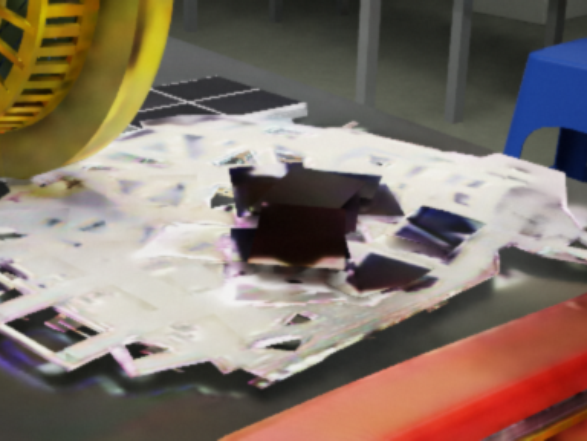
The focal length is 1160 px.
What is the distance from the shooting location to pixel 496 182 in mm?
587

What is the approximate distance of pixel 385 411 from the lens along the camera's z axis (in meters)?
0.279

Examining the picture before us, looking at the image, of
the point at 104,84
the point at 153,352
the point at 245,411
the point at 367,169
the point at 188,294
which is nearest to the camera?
the point at 245,411

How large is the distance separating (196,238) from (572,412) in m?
0.234

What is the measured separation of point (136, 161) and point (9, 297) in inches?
5.84

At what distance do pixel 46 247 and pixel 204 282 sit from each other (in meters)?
0.075

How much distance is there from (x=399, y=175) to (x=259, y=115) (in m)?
0.144

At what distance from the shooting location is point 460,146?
2.235 ft

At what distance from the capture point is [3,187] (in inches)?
23.10

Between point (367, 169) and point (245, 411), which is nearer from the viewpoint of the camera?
point (245, 411)

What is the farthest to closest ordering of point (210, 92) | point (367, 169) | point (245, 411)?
point (210, 92) > point (367, 169) > point (245, 411)

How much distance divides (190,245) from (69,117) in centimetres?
8.6

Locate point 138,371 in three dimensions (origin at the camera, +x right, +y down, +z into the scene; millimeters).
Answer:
(-53, 51, 394)

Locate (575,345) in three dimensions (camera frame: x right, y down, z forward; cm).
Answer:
(7.7, 3.4, 31.6)

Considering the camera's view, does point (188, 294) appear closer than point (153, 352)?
No

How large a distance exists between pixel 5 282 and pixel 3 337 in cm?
4.8

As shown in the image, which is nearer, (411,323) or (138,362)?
(138,362)

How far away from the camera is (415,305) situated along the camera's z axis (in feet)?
1.456

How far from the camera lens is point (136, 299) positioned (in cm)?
44.5

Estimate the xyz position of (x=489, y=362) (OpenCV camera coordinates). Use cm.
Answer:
(5.2, 3.7, 30.5)

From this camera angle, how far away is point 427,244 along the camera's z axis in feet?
1.607

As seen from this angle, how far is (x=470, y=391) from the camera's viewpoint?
0.951 feet

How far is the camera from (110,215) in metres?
0.526
